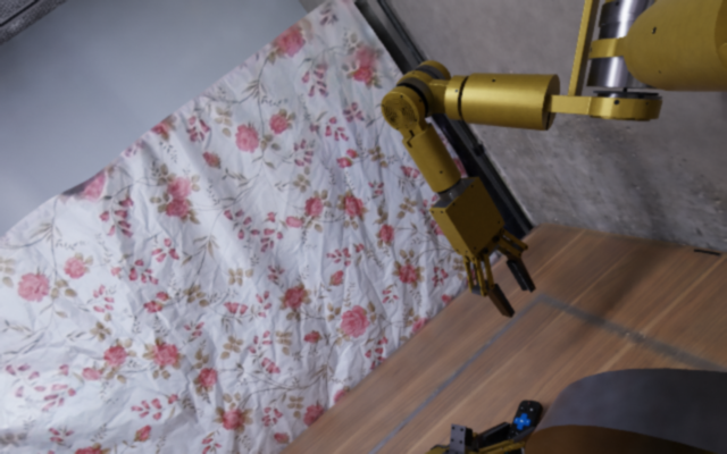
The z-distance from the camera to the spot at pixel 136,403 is 39.8 in.
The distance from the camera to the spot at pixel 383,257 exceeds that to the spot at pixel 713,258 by 16.1 in.
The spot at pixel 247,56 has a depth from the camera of 70.3 in.
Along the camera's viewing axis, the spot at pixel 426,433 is 34.2 in out.
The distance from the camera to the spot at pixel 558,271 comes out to 40.2 in.
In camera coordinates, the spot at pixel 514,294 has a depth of 41.7 in.
